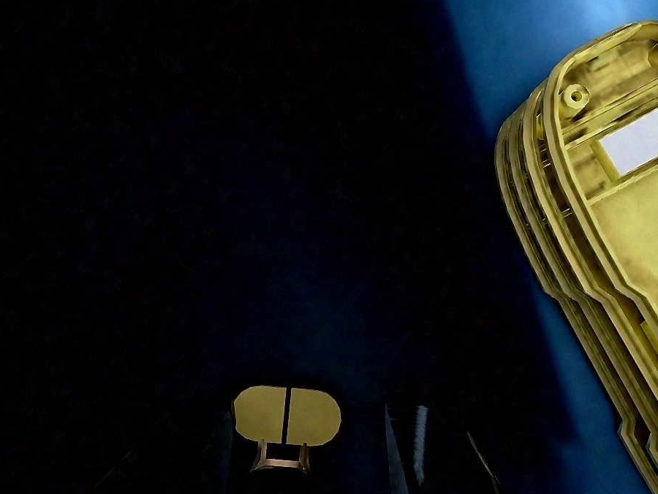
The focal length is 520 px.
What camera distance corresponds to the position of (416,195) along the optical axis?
4.03 inches

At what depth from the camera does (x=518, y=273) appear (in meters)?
0.102

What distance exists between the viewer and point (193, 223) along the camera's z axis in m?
0.102

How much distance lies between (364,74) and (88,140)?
5.6 centimetres

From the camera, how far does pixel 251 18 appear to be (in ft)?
0.342

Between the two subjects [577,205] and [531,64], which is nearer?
[577,205]

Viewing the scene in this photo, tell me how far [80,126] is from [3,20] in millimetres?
26

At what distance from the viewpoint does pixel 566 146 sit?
7.6 cm

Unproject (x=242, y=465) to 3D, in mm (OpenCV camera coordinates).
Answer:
(-17, 42, 100)

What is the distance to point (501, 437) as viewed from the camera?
0.100m

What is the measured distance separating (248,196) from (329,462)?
5.4 cm

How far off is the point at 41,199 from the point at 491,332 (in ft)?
0.302

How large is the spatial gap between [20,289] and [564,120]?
102mm

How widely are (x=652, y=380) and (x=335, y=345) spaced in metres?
0.054

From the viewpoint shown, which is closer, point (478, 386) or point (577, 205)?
point (577, 205)

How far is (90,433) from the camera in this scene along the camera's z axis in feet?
0.330

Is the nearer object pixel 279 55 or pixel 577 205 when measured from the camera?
pixel 577 205

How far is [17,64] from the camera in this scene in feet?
0.341

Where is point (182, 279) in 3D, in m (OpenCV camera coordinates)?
(-0.029, 0.006, 0.102)

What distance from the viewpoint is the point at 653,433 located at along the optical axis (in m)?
0.088

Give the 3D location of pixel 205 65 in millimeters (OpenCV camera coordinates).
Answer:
(-25, -36, 104)
